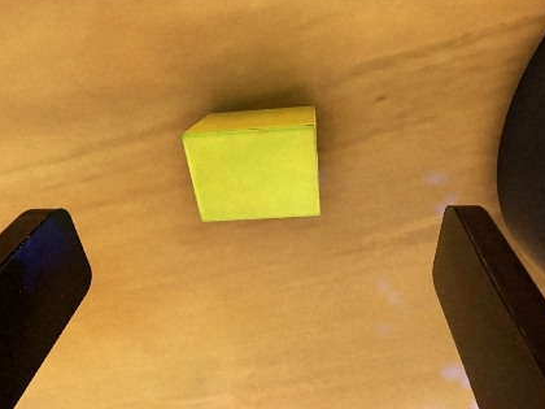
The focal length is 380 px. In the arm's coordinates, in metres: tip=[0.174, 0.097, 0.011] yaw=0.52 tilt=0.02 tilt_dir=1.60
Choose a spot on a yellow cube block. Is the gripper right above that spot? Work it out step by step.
Yellow cube block: at (236, 152)
Going straight down, the gripper lands at: (271, 175)
Error right in the image ≈ -0.009 m
Error up in the image ≈ 0.007 m
Image right, in the arm's axes = (cos(yaw), sin(yaw)) = (cos(0.52), sin(0.52)) = (0.868, 0.497)
Image up, in the arm's axes = (-sin(yaw), cos(yaw)) = (-0.497, 0.868)
Move = error right × image right + error up × image up = -0.009 × (0.868, 0.497) + 0.007 × (-0.497, 0.868) = (-0.011, 0.002) m
Target = tip + move = (0.174, 0.097) + (-0.011, 0.002) = (0.163, 0.099) m
Length of the move = √((-0.011)² + 0.002²) = 0.011 m
Lined up (within 0.02 m)? 0.011 < 0.02, so yes
